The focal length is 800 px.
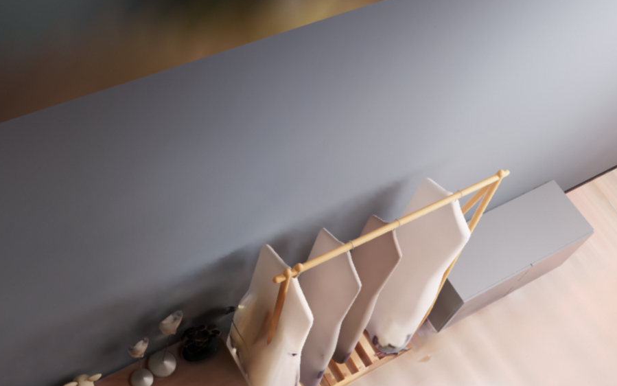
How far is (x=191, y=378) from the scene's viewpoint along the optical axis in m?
3.51

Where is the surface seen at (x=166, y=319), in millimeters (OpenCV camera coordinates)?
(-554, 491, 3116)

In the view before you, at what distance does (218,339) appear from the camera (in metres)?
3.62

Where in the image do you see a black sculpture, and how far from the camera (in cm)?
(202, 344), 349.1 cm

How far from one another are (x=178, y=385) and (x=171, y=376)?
2.00 inches

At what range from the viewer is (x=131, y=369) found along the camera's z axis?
347.4 cm

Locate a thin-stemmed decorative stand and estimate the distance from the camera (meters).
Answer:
(138, 381), 3.436 meters

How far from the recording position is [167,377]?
3.49 meters

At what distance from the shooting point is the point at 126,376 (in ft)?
11.34

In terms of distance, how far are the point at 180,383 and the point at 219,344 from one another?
24.6 centimetres

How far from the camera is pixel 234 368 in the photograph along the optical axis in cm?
356.6

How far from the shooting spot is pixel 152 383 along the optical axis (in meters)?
3.46

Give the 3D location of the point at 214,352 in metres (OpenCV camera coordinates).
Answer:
(-0.421, 0.715, 3.586)

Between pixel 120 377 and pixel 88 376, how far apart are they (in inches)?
10.67

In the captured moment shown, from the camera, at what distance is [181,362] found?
11.589ft

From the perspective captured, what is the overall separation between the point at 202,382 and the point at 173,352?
0.18 metres

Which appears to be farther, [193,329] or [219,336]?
[219,336]
